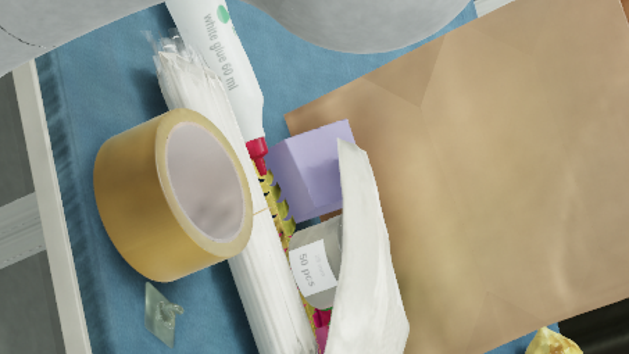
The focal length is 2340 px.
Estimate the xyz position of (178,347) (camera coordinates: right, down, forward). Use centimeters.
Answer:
(-8.3, 10.5, 143.5)

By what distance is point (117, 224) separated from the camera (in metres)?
1.409

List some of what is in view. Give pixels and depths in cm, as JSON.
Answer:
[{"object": "small round container", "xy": [307, 242], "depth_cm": 151.5}, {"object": "yellow tape roll", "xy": [179, 226], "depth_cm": 139.4}, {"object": "paper bag", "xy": [567, 167], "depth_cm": 153.8}]

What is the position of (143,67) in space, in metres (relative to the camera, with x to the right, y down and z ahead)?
(-0.110, -0.071, 1.512)

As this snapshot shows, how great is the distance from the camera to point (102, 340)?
138.3 cm

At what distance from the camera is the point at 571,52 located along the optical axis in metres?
1.531

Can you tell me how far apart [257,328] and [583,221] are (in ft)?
0.750

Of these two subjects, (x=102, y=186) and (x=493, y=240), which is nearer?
(x=102, y=186)

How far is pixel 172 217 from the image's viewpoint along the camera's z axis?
139.2cm

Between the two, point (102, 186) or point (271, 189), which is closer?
point (102, 186)

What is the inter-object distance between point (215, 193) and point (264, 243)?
1.89 inches

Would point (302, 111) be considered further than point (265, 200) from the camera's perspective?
Yes

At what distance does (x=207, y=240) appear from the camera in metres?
1.411

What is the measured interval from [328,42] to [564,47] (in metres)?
0.535

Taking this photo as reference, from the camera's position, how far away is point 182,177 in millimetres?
1481

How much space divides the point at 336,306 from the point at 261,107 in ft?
0.497

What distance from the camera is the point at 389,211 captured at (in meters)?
1.610

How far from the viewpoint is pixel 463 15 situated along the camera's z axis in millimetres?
1944
